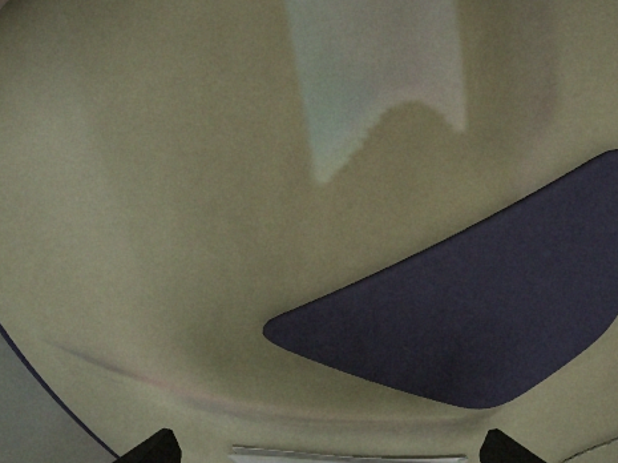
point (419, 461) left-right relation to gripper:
right
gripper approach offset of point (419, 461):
2.5 inches
